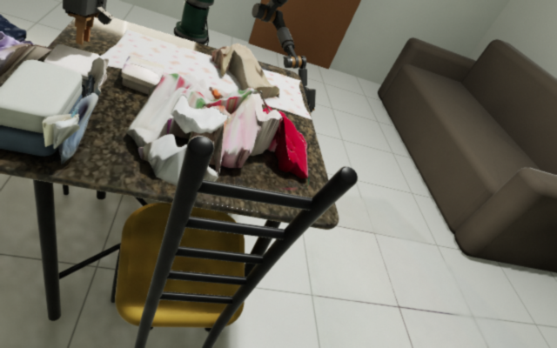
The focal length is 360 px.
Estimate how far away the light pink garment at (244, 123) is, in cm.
85.5
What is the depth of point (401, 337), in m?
1.614
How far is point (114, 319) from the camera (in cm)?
125.6
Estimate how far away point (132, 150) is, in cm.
78.4
